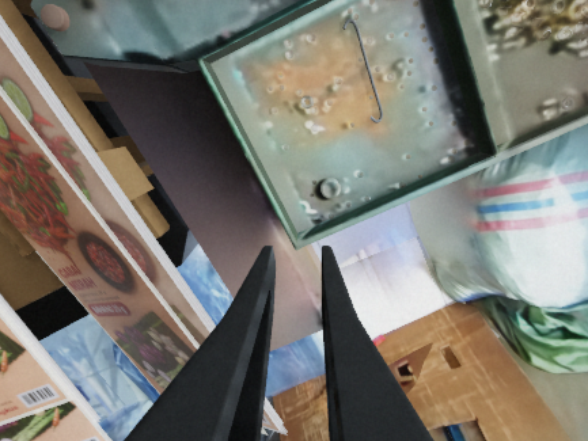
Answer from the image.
Input: Distance to the torn brown cardboard at 520,414 exceeds distance to the point at 306,170 by how much in mm?
Output: 589mm
Input: The point at 364,73 or the point at 162,379, which one's closer?
Output: the point at 364,73
Input: Quick one: depth of the point at 549,64 in mm?
Output: 162mm
Input: the point at 539,73 vs the point at 520,200, which is further away
Output: the point at 520,200
